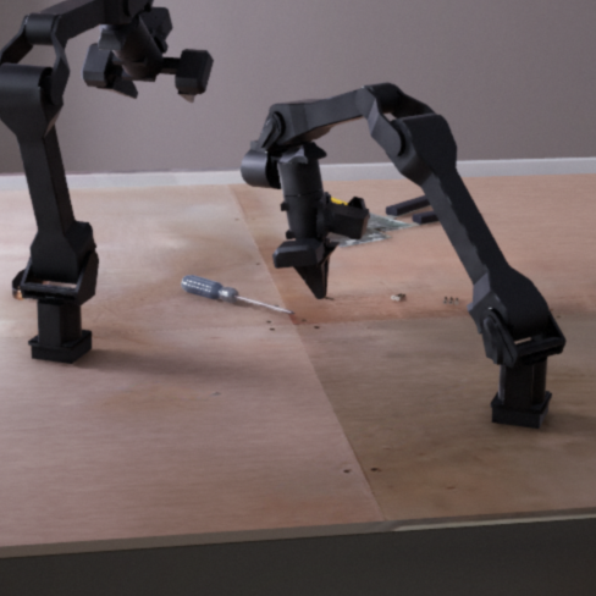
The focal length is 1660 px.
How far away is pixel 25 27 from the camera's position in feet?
6.746

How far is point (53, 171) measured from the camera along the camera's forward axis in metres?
2.091

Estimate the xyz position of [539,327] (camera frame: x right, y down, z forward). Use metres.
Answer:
(0.291, 0.036, 2.002)

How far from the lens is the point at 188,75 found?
233.8 centimetres

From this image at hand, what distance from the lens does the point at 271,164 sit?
7.616 feet

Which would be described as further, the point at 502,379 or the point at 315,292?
the point at 315,292

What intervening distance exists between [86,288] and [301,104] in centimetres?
37.9

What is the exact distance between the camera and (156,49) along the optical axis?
2340 mm

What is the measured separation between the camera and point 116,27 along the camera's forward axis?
7.398 ft

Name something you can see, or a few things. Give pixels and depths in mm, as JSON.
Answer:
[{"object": "blue handled screwdriver", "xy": [205, 283], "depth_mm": 2437}]

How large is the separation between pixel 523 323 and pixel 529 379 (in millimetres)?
68

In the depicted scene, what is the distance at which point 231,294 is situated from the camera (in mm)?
2412

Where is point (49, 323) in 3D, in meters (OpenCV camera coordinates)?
(-0.324, 0.033, 2.174)

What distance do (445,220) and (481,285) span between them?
0.322 ft

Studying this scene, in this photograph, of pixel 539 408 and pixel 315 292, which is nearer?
pixel 539 408

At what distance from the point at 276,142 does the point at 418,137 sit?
0.943ft

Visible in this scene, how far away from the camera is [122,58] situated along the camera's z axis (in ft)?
7.577

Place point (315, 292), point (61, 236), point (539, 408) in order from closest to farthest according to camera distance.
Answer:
point (539, 408) → point (61, 236) → point (315, 292)
